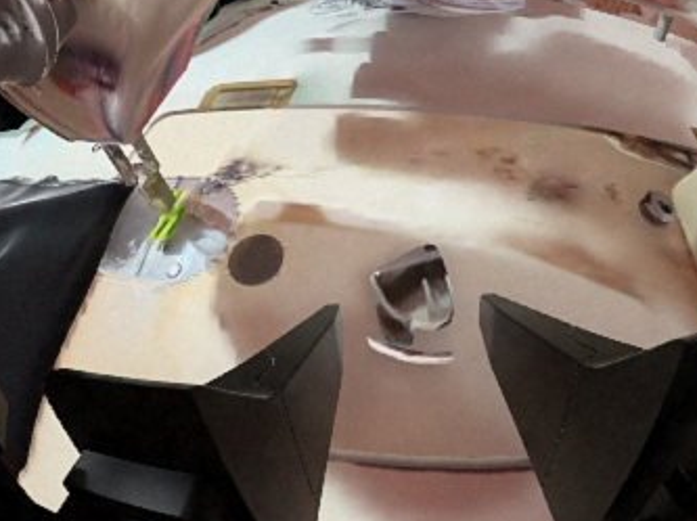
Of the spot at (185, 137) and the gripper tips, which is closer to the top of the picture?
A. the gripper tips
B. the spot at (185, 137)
B
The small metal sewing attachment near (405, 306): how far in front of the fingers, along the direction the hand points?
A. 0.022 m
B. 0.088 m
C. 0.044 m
A
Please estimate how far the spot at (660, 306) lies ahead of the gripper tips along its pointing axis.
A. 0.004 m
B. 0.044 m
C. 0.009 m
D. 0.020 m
D
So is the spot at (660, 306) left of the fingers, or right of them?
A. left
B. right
B
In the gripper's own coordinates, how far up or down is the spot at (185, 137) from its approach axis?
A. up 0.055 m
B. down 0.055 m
A
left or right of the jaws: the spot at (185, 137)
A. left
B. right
A
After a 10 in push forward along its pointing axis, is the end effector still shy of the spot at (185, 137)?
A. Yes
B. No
B
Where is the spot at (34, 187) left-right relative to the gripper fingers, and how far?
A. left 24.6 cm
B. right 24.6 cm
A
